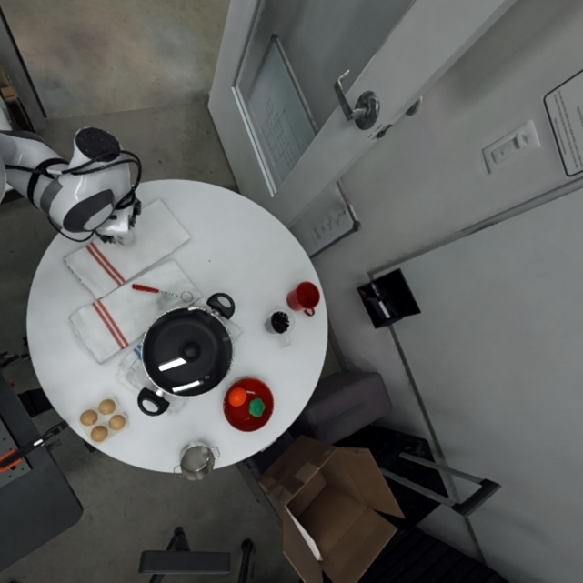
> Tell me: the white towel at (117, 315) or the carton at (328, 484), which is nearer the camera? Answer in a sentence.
Between the white towel at (117, 315) and the carton at (328, 484), the lens is nearest to the white towel.
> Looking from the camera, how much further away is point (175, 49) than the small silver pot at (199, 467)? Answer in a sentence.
Relative to the camera, point (175, 49) is deeper than the small silver pot at (199, 467) by 113.1 cm.
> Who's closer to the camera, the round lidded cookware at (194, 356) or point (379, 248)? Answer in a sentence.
Between the round lidded cookware at (194, 356) and point (379, 248), the one more in the foreground is the round lidded cookware at (194, 356).
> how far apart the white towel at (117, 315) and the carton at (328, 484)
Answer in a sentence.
The straight-line distance between the white towel at (117, 315) and the carton at (328, 484) is 102.6 cm.
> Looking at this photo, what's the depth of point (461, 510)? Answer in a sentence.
Point (461, 510) sits 87.9 cm from the camera.
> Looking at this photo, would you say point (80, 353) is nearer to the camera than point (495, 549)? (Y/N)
Y
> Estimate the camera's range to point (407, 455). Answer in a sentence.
The camera sees point (407, 455) at a depth of 124.6 cm.
